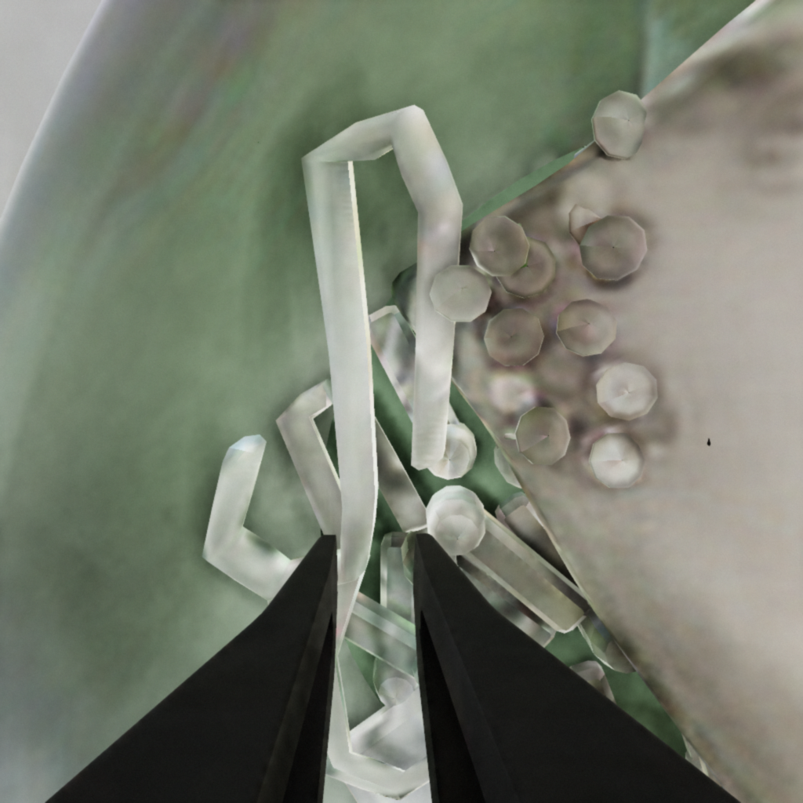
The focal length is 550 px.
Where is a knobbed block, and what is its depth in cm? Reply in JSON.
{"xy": [467, 524], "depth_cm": 12.4}
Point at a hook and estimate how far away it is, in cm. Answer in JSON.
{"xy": [349, 417], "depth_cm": 11.0}
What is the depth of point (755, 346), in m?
0.092
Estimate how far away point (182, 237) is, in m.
0.089
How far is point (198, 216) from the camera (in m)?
0.089
